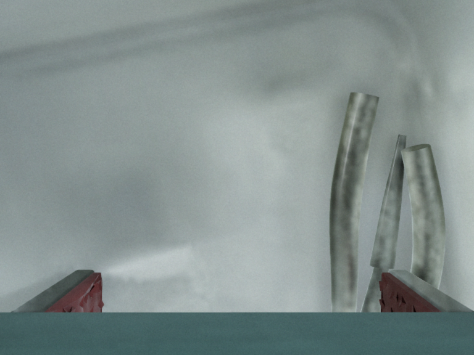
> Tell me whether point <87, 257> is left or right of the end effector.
left
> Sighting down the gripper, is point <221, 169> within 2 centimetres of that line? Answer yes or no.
no
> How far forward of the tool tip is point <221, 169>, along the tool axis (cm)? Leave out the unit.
1.4
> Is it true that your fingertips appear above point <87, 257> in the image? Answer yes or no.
no
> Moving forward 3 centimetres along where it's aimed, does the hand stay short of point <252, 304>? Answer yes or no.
no
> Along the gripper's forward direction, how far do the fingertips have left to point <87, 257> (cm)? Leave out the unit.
1.4
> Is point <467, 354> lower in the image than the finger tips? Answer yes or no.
yes
